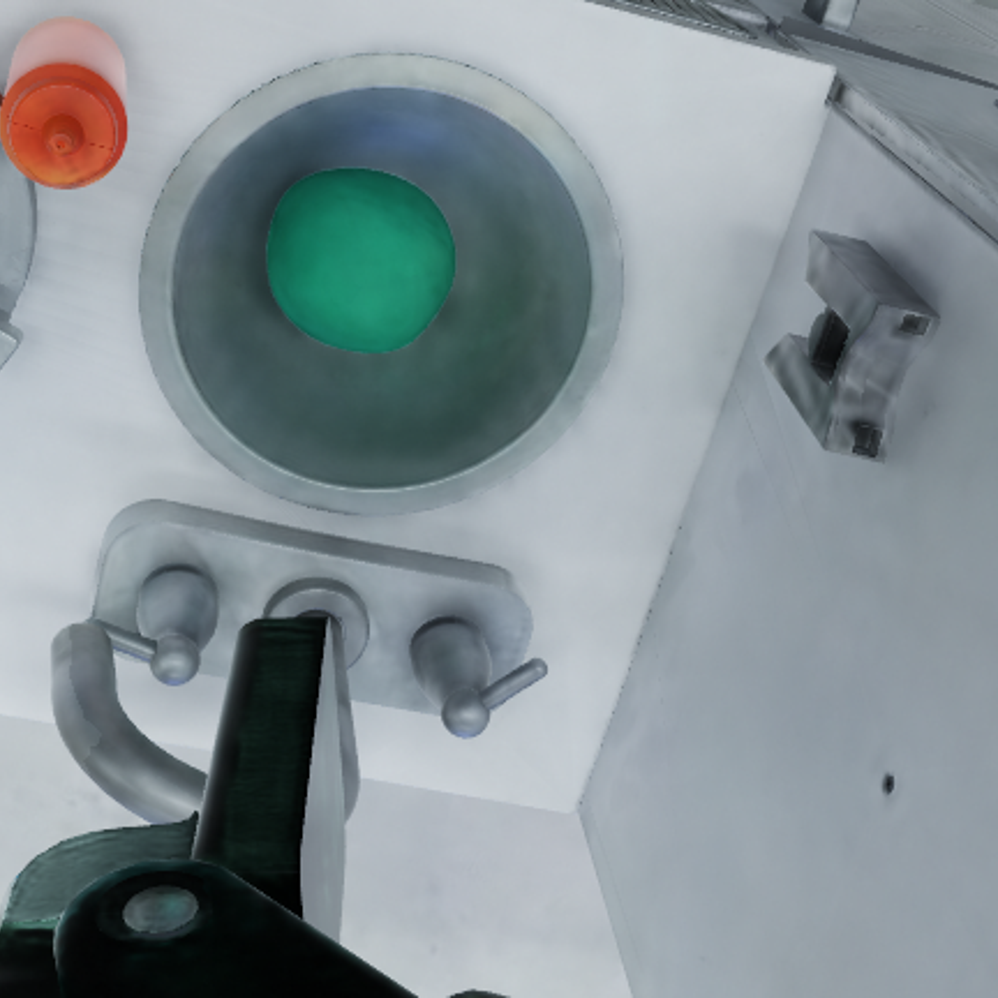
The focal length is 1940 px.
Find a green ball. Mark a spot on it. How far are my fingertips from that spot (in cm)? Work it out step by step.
Where the fingertips would meet: pixel (831, 635), depth: about 16.7 cm
Green ball: pixel (377, 266), depth: about 65.6 cm
Ahead = object depth - fingertip depth = 65.6 - 16.7 = 48.9 cm
Right of the fingertips: about -5.4 cm
Down from the fingertips: about -9.0 cm
Straight-line distance = sqrt(ahead^2 + right^2 + down^2) = sqrt(48.9^2 + (-5.4)^2 + (-9.0)^2) = 50.0 cm
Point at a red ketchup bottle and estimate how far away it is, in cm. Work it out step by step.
Pixel: (56, 125)
Edge pixels: (2, 102), (126, 102)
Span in the image = 126 - 2 = 124 px
True span: about 3.4 cm
Distance = focal length * true span / span in the image = 1940 * 3.4 / 124 = 53.2 cm
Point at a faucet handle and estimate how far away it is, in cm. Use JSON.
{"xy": [179, 613], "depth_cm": 65.2}
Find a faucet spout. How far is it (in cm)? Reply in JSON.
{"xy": [93, 675], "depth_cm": 57.0}
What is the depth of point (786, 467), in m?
0.621
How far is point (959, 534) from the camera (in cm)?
49.8
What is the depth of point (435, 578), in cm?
69.0
